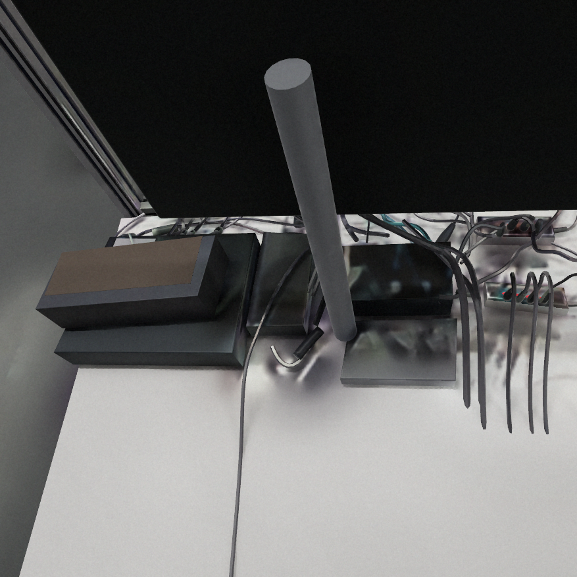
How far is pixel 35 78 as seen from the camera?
641 millimetres

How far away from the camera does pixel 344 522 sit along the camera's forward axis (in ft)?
1.818

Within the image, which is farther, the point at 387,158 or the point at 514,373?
the point at 514,373

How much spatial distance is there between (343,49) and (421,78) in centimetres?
6.1

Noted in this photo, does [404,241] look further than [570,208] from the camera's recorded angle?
Yes

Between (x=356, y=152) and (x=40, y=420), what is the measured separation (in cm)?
151.8

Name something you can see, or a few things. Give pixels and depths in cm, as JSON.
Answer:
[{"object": "dark box", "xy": [186, 289], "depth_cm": 62.4}]

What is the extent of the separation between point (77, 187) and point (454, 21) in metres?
2.071

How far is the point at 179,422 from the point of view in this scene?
0.658 m

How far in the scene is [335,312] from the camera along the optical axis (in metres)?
0.571

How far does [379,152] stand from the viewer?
40.9 centimetres

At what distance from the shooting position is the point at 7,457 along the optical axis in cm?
148.6

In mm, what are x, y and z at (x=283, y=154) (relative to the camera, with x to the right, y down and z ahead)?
(-5, -120, 426)

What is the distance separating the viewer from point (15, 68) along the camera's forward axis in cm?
62.9

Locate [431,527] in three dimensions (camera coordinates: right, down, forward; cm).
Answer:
(16.3, 27.2, 53.3)

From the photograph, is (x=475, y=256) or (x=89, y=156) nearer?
(x=475, y=256)

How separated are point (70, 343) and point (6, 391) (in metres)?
1.151

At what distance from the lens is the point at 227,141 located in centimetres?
42.1
